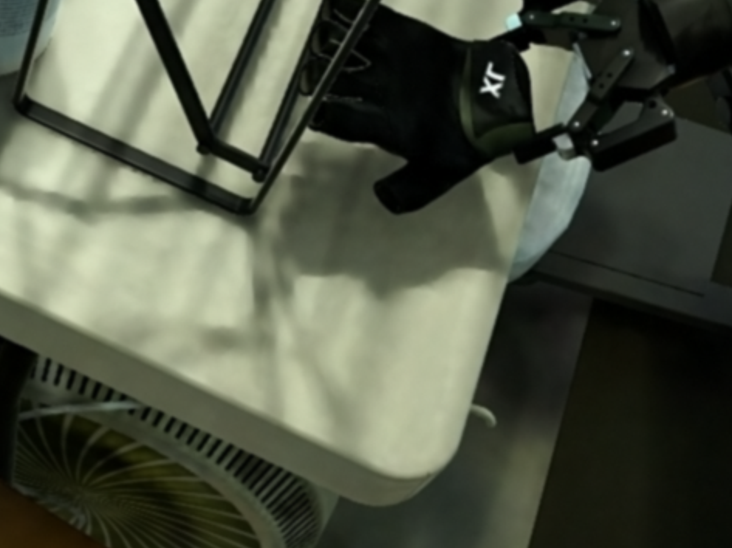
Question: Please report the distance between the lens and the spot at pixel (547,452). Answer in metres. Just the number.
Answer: 2.04

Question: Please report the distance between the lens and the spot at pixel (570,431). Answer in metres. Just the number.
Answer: 2.05

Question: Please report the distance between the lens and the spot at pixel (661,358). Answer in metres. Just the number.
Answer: 2.18

